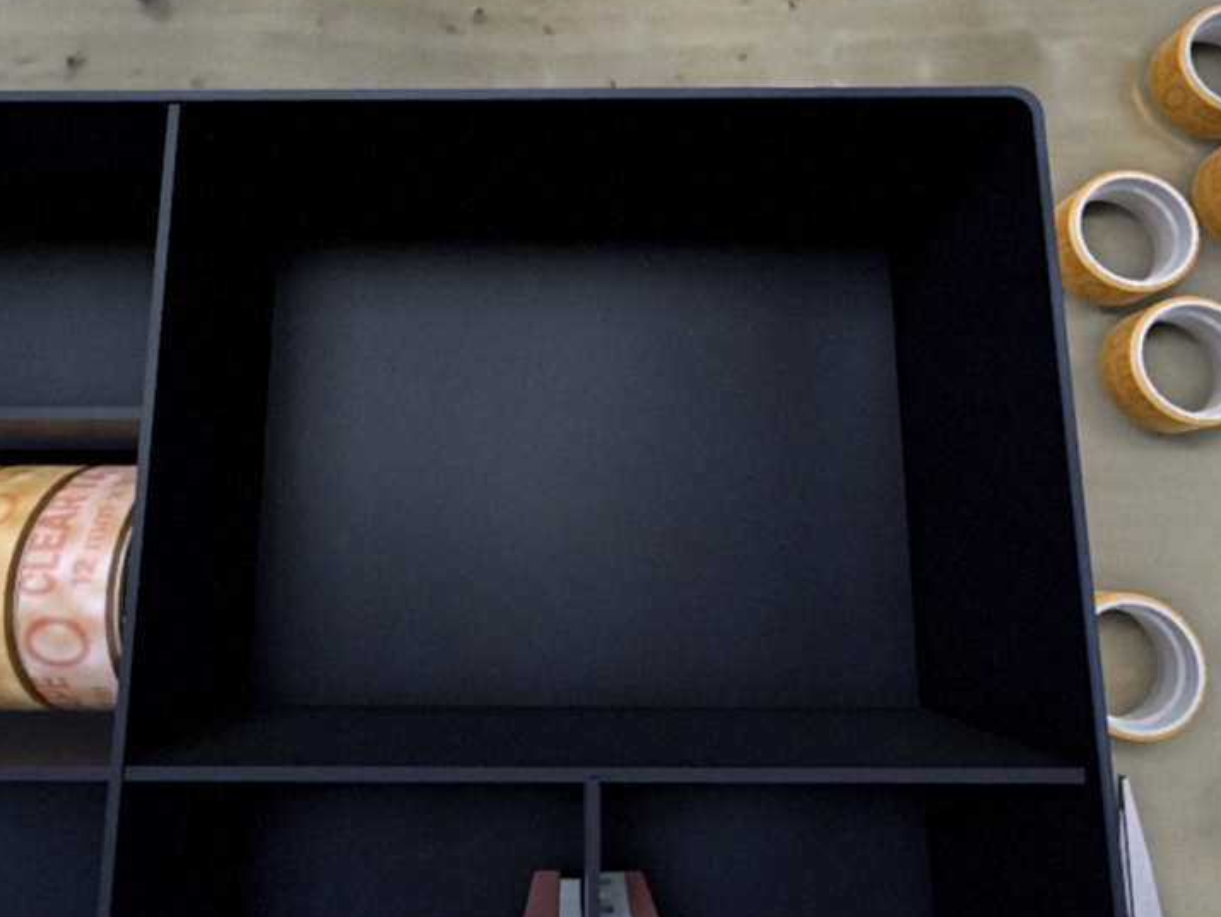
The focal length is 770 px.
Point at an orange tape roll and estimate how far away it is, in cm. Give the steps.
Position in the image: (1124, 368)
Opposite edges: (1165, 301), (1197, 427)
Span in pixels = √((1197 - 1165)² + (427 - 301)²) = 130 px
Real span ≈ 3.4 cm
Depth = focal length × real span / span in pixels = 770 × 3.4 / 130 = 20.1 cm
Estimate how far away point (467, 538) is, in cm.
13.4
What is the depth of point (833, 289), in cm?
14.0
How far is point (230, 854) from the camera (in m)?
0.123
